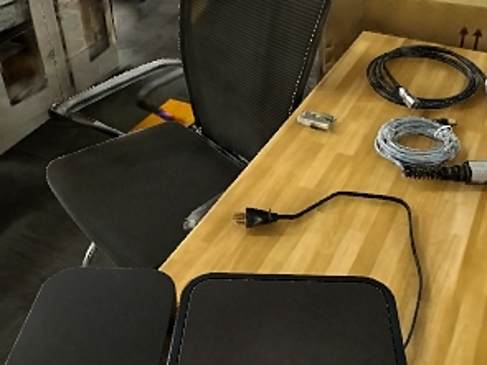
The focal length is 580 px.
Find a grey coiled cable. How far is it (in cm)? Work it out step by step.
Pixel: (416, 123)
Edge pixels: (378, 142), (460, 142)
Span in pixels = 460 - 378 = 82 px
Actual span ~ 14.3 cm
Distance from the camera = focal length * actual span / span in pixels = 580 * 14.3 / 82 = 101.1 cm
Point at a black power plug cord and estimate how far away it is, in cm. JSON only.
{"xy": [253, 215], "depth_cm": 82.3}
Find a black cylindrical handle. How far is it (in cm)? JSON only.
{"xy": [468, 175], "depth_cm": 91.3}
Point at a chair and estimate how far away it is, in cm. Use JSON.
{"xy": [263, 0], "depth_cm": 121.3}
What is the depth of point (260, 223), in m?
0.830
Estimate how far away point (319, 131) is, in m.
1.053
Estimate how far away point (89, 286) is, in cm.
32.9
